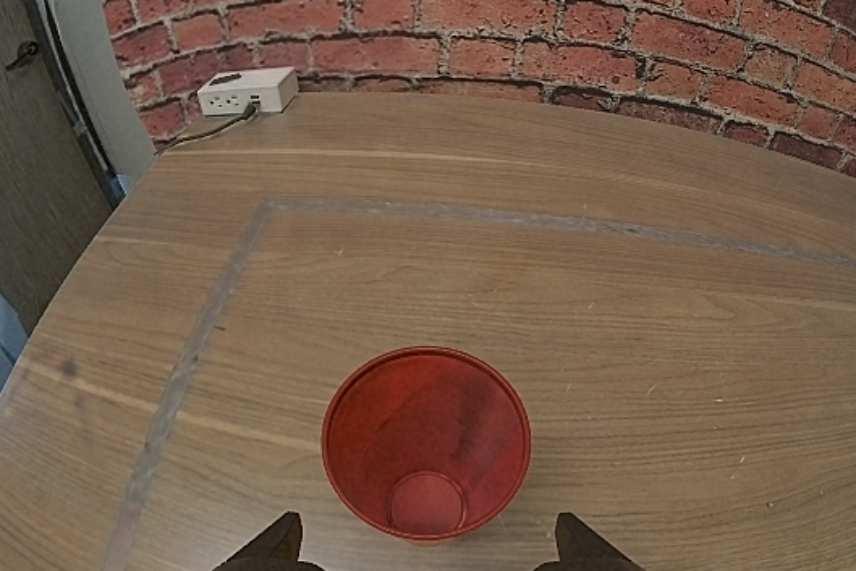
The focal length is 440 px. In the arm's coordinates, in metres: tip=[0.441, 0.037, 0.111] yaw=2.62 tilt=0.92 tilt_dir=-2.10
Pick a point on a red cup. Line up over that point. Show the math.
Red cup: at (449, 444)
Where the gripper would land: (428, 542)
Error right in the picture: about 0.012 m
Error up in the picture: about 0.060 m
Picture right, in the arm's axes = (cos(yaw), sin(yaw)) = (cos(2.62), sin(2.62)) = (-0.867, 0.498)
Picture up, in the arm's axes = (-sin(yaw), cos(yaw)) = (-0.498, -0.867)
Move = error right * picture right + error up * picture up = 0.012 * (-0.867, 0.498) + 0.060 * (-0.498, -0.867) = (-0.040, -0.046) m
Target = tip + move = (0.441, 0.037) + (-0.040, -0.046) = (0.401, -0.009) m
Distance to move = sqrt((-0.040)^2 + (-0.046)^2) = 0.061 m
Lined up before the move (within 0.02 m)? 0.061 >= 0.02, so no
